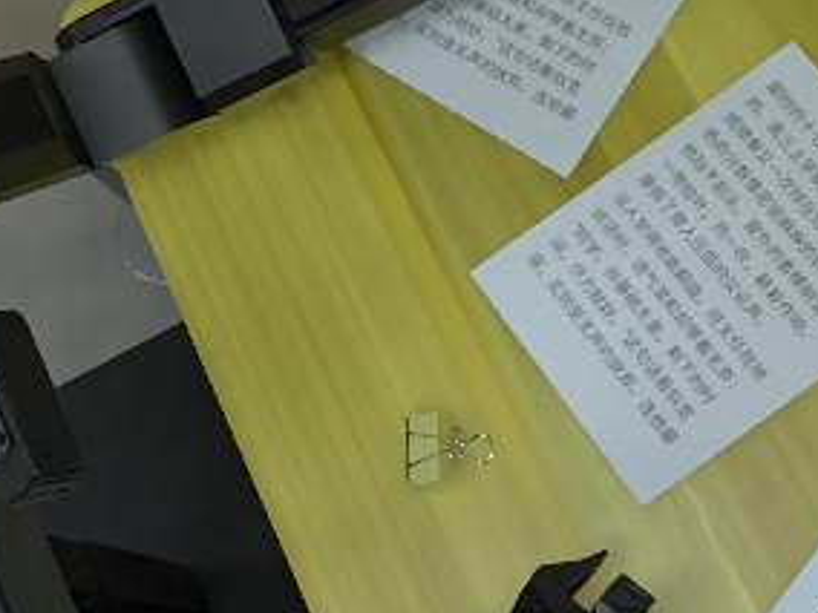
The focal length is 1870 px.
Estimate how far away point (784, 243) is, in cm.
134.9
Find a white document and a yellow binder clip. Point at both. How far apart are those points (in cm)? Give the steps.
White document: at (695, 315), depth ~ 134.9 cm
Yellow binder clip: at (424, 461), depth ~ 135.8 cm
Gap in the image plane ~ 22.2 cm
Depth gap = 135.8 - 134.9 = 0.9 cm
Total distance = sqrt(gap in the image plane**2 + depth gap**2) = sqrt(22.2**2 + 0.9**2) = 22.2 cm
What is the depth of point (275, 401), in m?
1.411
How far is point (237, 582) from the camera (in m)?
1.863
